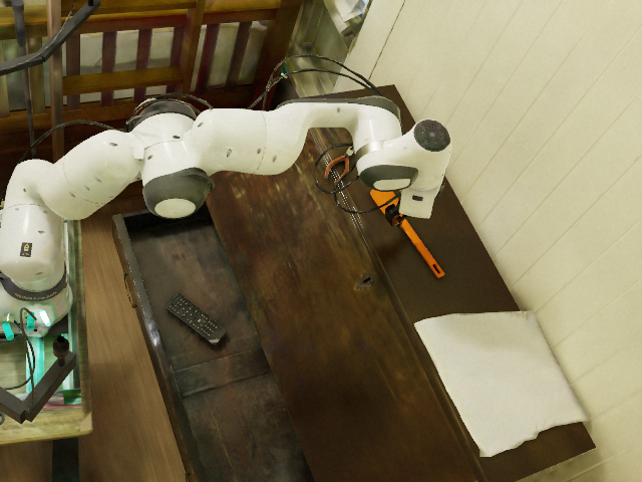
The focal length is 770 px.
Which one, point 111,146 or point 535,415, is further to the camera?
point 535,415

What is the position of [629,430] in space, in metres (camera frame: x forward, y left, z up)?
(1.537, -0.617, -0.378)

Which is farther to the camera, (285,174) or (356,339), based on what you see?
(285,174)

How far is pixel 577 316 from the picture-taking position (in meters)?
1.604

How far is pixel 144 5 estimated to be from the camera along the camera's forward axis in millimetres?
1976

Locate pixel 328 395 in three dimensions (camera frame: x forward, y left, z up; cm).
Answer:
(168.5, -1.6, -33.8)

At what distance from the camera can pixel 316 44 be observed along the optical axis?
8.061 feet

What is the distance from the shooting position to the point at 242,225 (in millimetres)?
1888

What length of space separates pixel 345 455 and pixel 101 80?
1258 mm

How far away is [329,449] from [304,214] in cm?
53.8

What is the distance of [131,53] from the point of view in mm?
2269

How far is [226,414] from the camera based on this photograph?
1.820 meters

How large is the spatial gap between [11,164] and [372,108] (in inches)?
59.81

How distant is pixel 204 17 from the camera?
7.242 ft

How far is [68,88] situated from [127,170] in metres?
0.963

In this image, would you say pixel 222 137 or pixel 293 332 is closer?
pixel 222 137

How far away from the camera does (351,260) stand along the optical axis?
1.729 m
